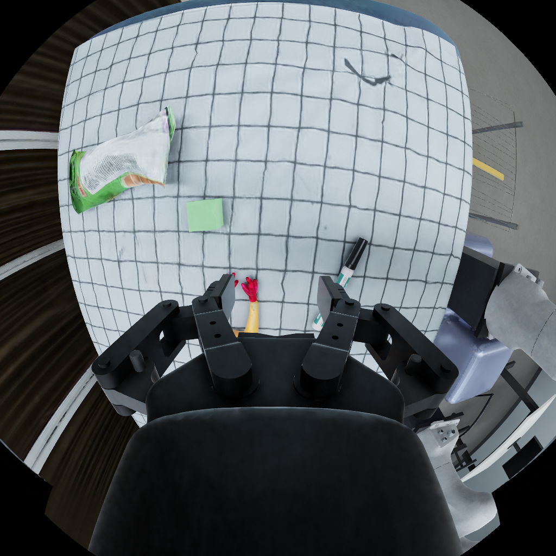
Question: What offset, measured in the gripper's frame, separates the fingertips from the snack bag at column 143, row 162?
Answer: 15 cm left, then 11 cm up, then 10 cm forward

Question: What offset, measured in the gripper's frame, separates the fingertips from the spot at column 210, row 196?
Answer: 9 cm left, then 6 cm up, then 15 cm forward

Question: What offset, measured in the gripper's frame, separates the fingertips from the green cube?
Answer: 9 cm left, then 5 cm up, then 11 cm forward

Question: What offset, measured in the gripper's frame, separates the fingertips from the spot at column 334, row 36?
Answer: 8 cm right, then 31 cm up, then 15 cm forward

Question: What offset, measured in the gripper's frame, separates the fingertips from the spot at column 70, row 149?
Answer: 35 cm left, then 18 cm up, then 15 cm forward

Question: Relative to the hand, does the yellow rubber chicken fall on the left or right?
Answer: left

